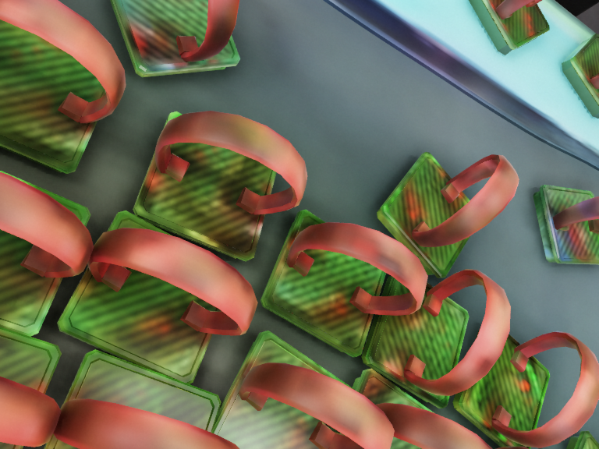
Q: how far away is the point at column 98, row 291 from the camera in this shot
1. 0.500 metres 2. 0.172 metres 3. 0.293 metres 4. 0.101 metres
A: 2. 0.172 metres
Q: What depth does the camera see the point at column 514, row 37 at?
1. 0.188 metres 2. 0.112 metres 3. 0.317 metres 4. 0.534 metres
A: 3. 0.317 metres
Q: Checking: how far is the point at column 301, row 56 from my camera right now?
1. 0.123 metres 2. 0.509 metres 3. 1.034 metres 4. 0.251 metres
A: 4. 0.251 metres
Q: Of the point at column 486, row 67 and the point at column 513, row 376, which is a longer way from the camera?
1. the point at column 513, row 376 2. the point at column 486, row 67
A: 2. the point at column 486, row 67
